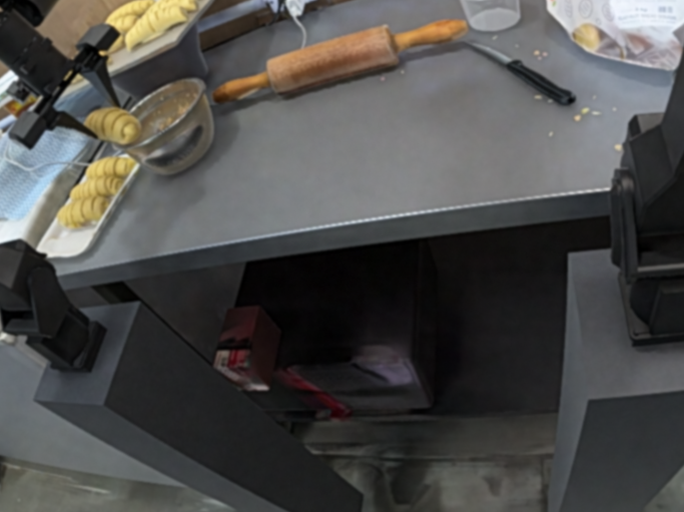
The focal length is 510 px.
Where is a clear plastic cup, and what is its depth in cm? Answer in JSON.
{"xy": [499, 3], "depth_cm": 61.4}
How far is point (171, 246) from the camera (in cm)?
64.7
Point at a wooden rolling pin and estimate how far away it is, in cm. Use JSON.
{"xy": [337, 64], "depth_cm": 68.6}
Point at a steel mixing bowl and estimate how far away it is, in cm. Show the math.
Position in the image: (167, 122)
Opposite edges: (129, 157), (208, 104)
Size in pixels = √((208 - 129)² + (157 - 104)²) = 95 px
Actual size ≈ 13.9 cm
Depth = focal length × actual size / size in pixels = 510 × 13.9 / 95 = 74.6 cm
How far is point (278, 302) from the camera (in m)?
1.13
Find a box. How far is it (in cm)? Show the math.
Position in the image: (242, 329)
Opposite edges: (217, 341), (276, 353)
Size in pixels = √((276 - 217)² + (353 - 341)²) = 60 px
Actual size ≈ 12.4 cm
Depth = focal length × actual size / size in pixels = 510 × 12.4 / 60 = 105.4 cm
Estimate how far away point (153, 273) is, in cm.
68.5
